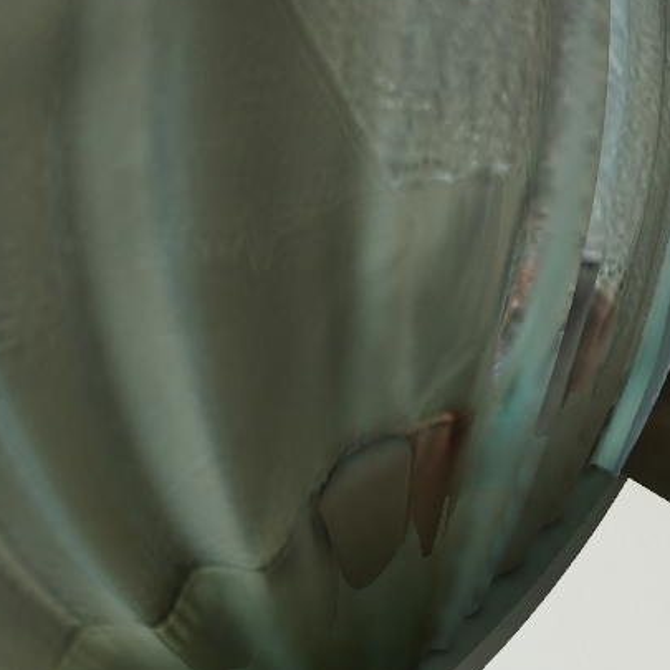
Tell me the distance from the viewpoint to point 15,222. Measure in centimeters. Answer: I'd estimate 9.8 centimeters.
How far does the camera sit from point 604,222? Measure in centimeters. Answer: The depth is 35.0 centimeters.
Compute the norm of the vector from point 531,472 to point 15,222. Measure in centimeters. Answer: About 62.3 centimeters.
